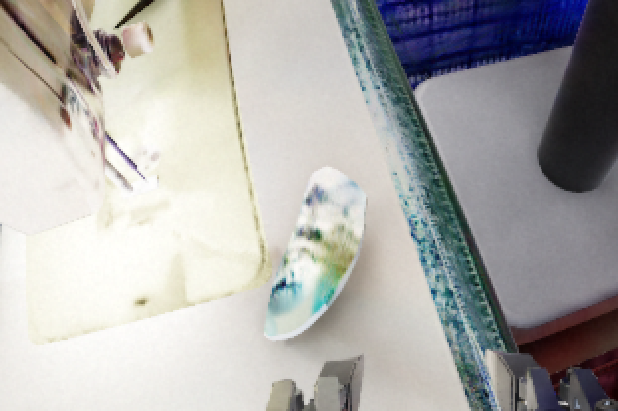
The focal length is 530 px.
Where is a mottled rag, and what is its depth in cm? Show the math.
Pixel: (336, 235)
Edges: (293, 335), (347, 176)
Apparent size = √((347 - 293)² + (335 - 176)²) = 168 px
Physical size ≈ 9.1 cm
Depth = focal length × physical size / apparent size = 530 × 9.1 / 168 = 28.7 cm
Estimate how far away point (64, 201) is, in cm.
23.0
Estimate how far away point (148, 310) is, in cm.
30.5
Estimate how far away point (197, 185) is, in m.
0.341
